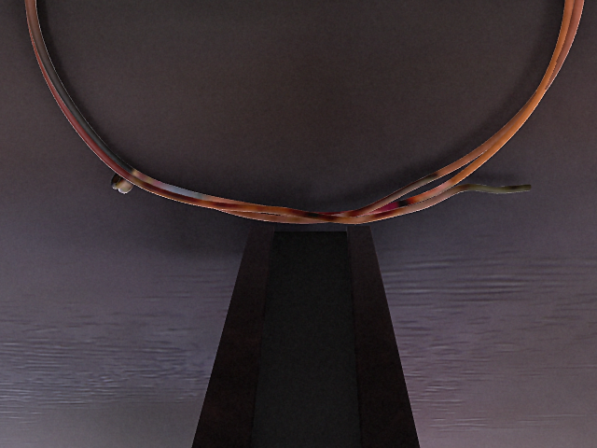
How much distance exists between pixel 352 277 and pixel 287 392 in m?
0.023

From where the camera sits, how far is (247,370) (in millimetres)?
67

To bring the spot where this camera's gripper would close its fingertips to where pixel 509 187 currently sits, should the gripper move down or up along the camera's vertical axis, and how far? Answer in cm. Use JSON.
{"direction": "up", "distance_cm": 1.7}

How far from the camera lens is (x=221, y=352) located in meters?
0.070

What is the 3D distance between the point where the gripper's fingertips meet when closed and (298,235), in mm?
10

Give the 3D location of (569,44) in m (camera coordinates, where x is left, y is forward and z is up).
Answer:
(-0.042, 0.073, 0.028)

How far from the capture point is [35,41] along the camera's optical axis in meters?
0.074

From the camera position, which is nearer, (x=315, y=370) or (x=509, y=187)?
(x=315, y=370)

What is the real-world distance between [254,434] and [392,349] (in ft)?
0.073

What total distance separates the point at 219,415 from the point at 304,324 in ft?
0.060

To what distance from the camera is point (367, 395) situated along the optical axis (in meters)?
0.064

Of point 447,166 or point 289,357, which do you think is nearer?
point 289,357

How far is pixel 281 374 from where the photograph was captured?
68mm

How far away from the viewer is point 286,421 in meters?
0.062

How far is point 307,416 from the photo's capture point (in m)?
0.063

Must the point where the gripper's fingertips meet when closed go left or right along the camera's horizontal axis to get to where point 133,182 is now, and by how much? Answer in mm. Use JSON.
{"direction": "left", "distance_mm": 33}

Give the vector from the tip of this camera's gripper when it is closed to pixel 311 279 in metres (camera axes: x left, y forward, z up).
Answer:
(0.000, -0.014, 0.001)

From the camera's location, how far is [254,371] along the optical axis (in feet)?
0.220

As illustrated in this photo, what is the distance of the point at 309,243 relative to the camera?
3.45 inches

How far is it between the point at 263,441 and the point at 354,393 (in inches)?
0.53

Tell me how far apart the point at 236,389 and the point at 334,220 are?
4.1cm

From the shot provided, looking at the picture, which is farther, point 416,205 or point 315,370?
point 416,205

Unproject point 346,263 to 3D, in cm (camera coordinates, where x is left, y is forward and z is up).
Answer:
(-0.8, 8.4, -0.7)

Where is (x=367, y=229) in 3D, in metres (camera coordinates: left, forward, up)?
(-0.013, 0.089, -0.001)
